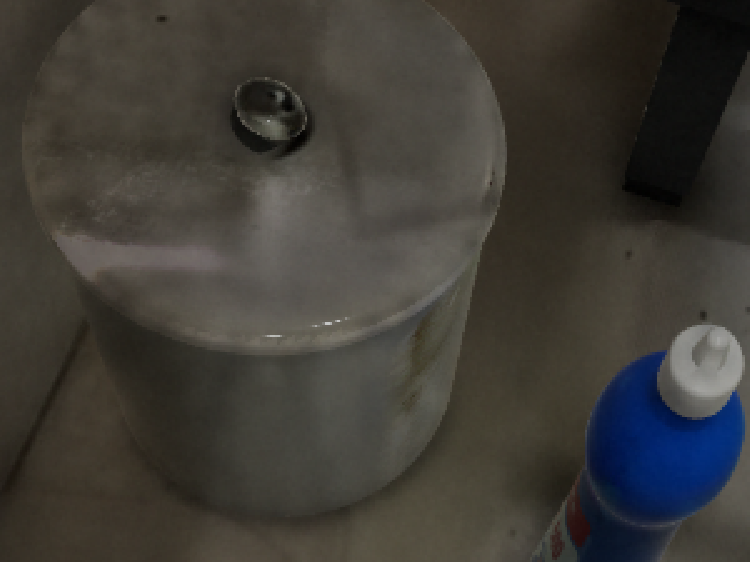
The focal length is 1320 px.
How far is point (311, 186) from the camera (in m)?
0.556
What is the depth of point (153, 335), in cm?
54.9
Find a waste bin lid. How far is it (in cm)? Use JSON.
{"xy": [293, 98], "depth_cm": 55.2}
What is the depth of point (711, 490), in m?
0.541
